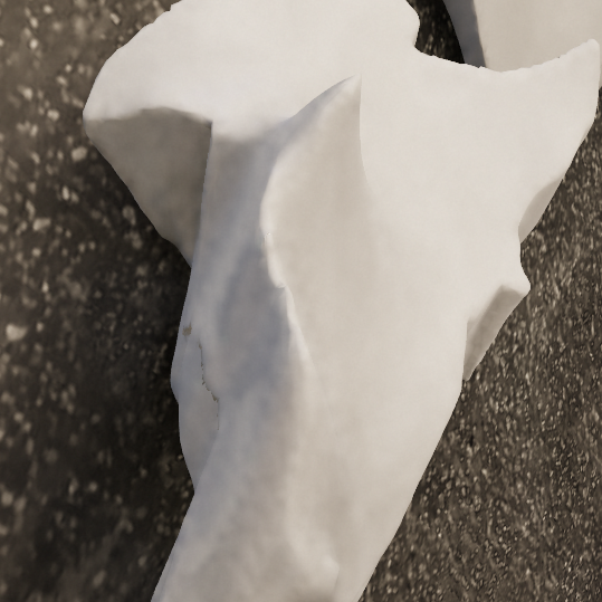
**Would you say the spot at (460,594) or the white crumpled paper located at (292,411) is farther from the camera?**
The spot at (460,594)

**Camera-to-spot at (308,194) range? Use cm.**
10.7 cm

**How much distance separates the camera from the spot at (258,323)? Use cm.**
10.7 cm

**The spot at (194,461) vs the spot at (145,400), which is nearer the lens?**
The spot at (194,461)

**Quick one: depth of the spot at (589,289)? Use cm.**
33.3 cm

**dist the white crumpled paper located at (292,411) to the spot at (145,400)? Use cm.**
11.2 cm

